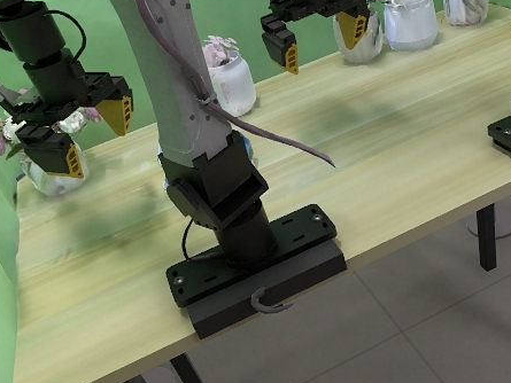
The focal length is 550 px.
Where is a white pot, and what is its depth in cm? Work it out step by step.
Pixel: (420, 20)
Edges: (384, 20), (435, 10)
Size in pixels = √((435 − 384)² + (20 − 10)²) = 52 px
Actual size ≈ 10.0 cm
Distance from the camera = focal length × actual size / size in pixels = 550 × 10.0 / 52 = 105.8 cm
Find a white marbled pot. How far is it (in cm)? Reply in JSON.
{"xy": [459, 2], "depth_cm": 110.4}
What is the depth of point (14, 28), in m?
0.602
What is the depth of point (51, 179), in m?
0.896
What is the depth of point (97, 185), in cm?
91.8
